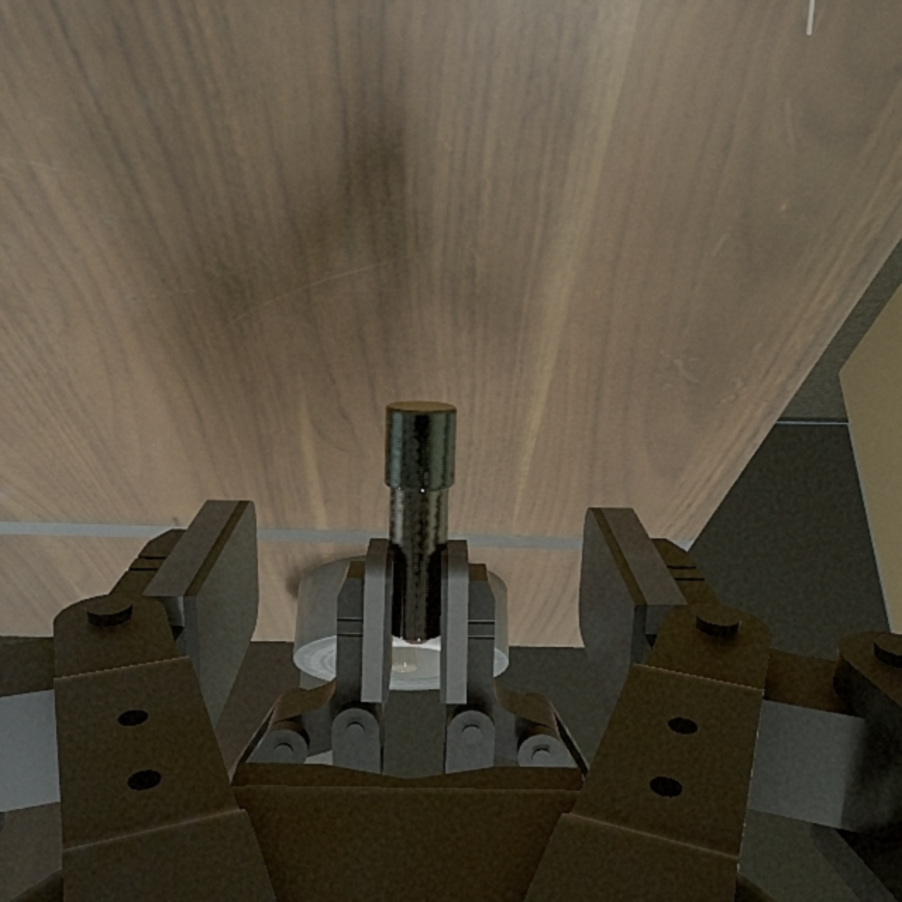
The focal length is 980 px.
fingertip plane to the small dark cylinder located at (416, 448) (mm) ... 84
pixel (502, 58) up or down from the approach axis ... up
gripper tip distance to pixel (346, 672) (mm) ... 104
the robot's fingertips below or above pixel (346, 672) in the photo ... above
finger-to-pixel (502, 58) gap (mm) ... 172
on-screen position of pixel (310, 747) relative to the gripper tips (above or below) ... below
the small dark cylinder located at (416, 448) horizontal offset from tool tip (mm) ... left: 2
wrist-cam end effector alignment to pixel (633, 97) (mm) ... right: 59, then up: 76
